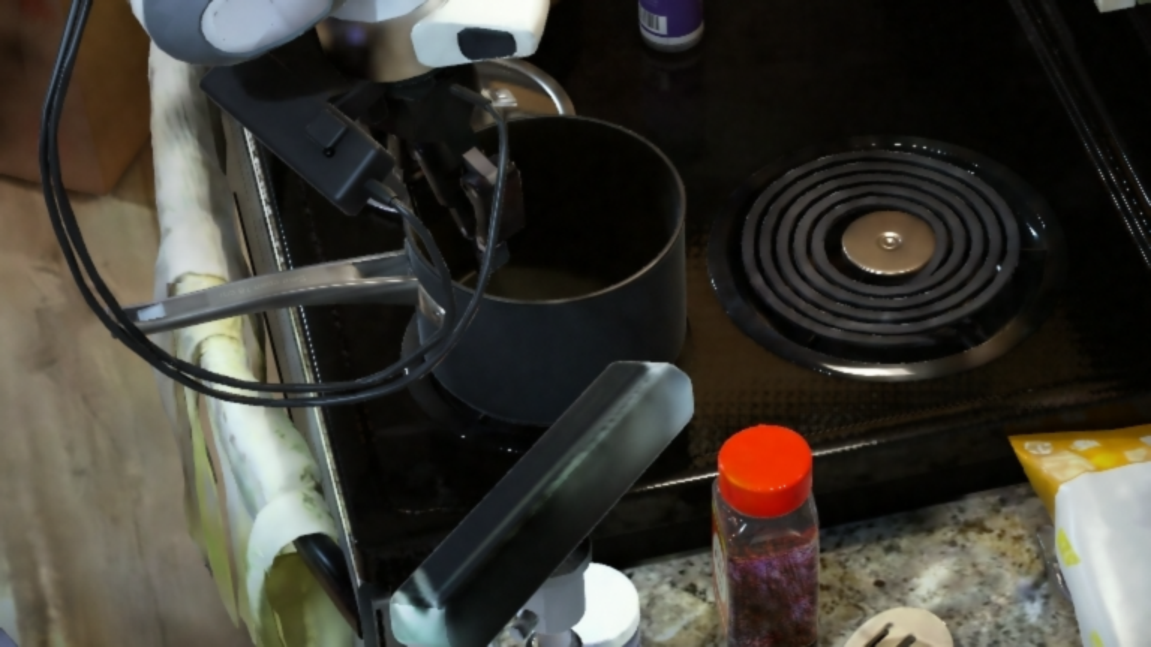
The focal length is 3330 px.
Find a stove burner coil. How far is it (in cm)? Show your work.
Location: (874, 244)
Endpoints: (742, 251), (1020, 248)
Apparent span = sqrt((1020 - 742)^2 + (251 - 248)^2) = 278 px
True span ≈ 18.2 cm
Depth = focal length * true span / apparent span = 3330 * 18.2 / 278 = 218.0 cm
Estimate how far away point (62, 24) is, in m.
3.41
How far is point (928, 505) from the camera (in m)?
2.11
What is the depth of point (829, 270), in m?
2.17
